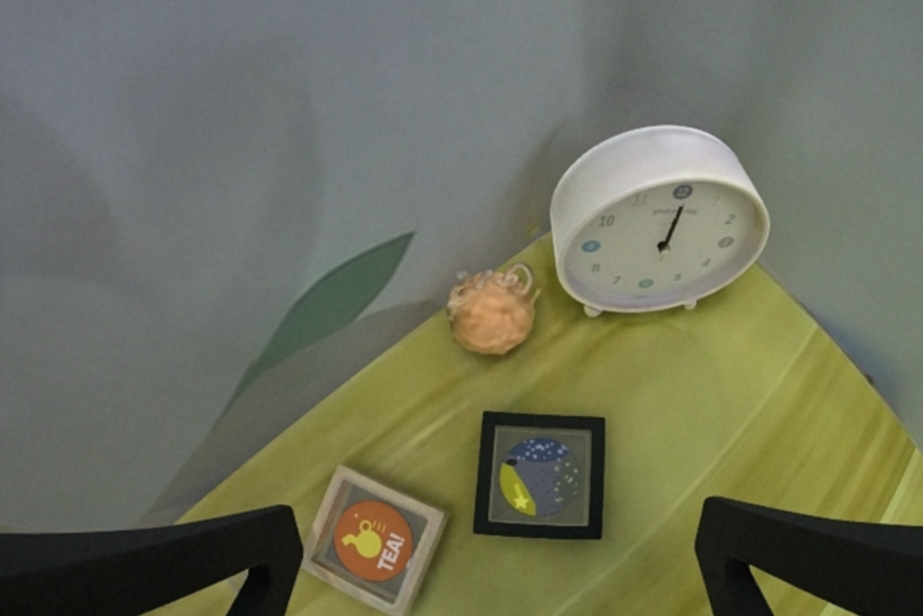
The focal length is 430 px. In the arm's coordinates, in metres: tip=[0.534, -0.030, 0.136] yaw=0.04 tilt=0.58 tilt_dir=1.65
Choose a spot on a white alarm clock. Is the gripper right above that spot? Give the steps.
White alarm clock: pixel (687, 187)
Where the gripper would land: (512, 518)
Gap right in the picture ≈ 0.085 m
Gap up in the picture ≈ 0.141 m
Picture right, in the arm's axes = (cos(yaw), sin(yaw)) = (cos(0.04), sin(0.04)) = (0.999, 0.040)
Picture up, in the arm's axes = (-sin(yaw), cos(yaw)) = (-0.040, 0.999)
Move = gap right × picture right + gap up × picture up = 0.085 × (0.999, 0.040) + 0.141 × (-0.040, 0.999) = (0.079, 0.144) m
New position = tip + move = (0.534, -0.030) + (0.079, 0.144) = (0.613, 0.114) m
Length of the move = √(0.079² + 0.144²) = 0.164 m
Lined up (within 0.02 m)? 0.164 ≥ 0.02, so no
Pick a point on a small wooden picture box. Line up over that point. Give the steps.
Small wooden picture box: pixel (360, 567)
Where the gripper would land: (512, 518)
Gap right in the picture ≈ -0.084 m
Gap up in the picture ≈ -0.033 m
Picture right, in the arm's axes = (cos(yaw), sin(yaw)) = (cos(0.04), sin(0.04)) = (0.999, 0.040)
Picture up, in the arm's axes = (-sin(yaw), cos(yaw)) = (-0.040, 0.999)
Move = gap right × picture right + gap up × picture up = -0.084 × (0.999, 0.040) + (-0.033) × (-0.040, 0.999) = (-0.083, -0.036) m
New position = tip + move = (0.534, -0.030) + (-0.083, -0.036) = (0.451, -0.066) m
Length of the move = √((-0.083)² + (-0.036)²) = 0.090 m
Lined up before the move (within 0.02 m)? 0.090 ≥ 0.02, so no
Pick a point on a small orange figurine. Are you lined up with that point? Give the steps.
Small orange figurine: pixel (487, 298)
Where the gripper would land: (512, 518)
Gap right in the picture ≈ -0.012 m
Gap up in the picture ≈ 0.117 m
Picture right, in the arm's axes = (cos(yaw), sin(yaw)) = (cos(0.04), sin(0.04)) = (0.999, 0.040)
Picture up, in the arm's axes = (-sin(yaw), cos(yaw)) = (-0.040, 0.999)
Move = gap right × picture right + gap up × picture up = -0.012 × (0.999, 0.040) + 0.117 × (-0.040, 0.999) = (-0.017, 0.116) m
New position = tip + move = (0.534, -0.030) + (-0.017, 0.116) = (0.517, 0.086) m
Length of the move = √((-0.017)² + 0.116²) = 0.117 m
Lined up (within 0.02 m)? 0.117 ≥ 0.02, so no
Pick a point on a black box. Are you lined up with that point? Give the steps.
Black box: pixel (574, 448)
Where the gripper would land: (512, 518)
Gap right in the picture ≈ 0.035 m
Gap up in the picture ≈ 0.038 m
Picture right, in the arm's axes = (cos(yaw), sin(yaw)) = (cos(0.04), sin(0.04)) = (0.999, 0.040)
Picture up, in the arm's axes = (-sin(yaw), cos(yaw)) = (-0.040, 0.999)
Move = gap right × picture right + gap up × picture up = 0.035 × (0.999, 0.040) + 0.038 × (-0.040, 0.999) = (0.033, 0.039) m
New position = tip + move = (0.534, -0.030) + (0.033, 0.039) = (0.567, 0.009) m
Length of the move = √(0.033² + 0.039²) = 0.051 m
Lined up (within 0.02 m)? 0.051 ≥ 0.02, so no
